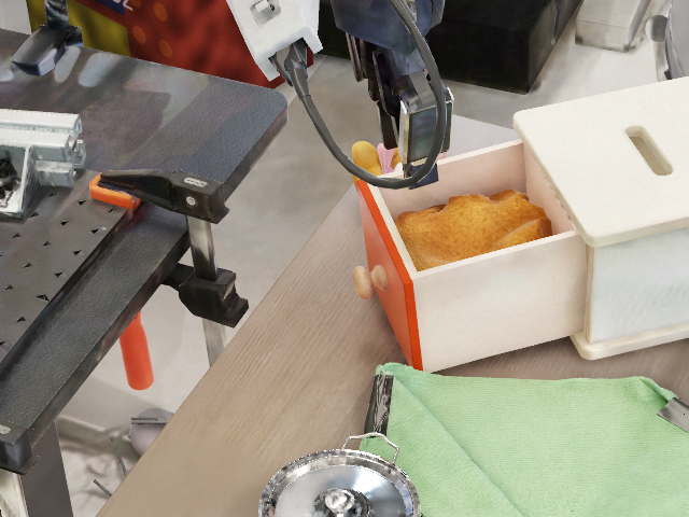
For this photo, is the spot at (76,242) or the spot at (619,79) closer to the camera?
The spot at (76,242)
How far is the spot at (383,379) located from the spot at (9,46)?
0.49 m
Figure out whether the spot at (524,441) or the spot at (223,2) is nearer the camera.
The spot at (524,441)
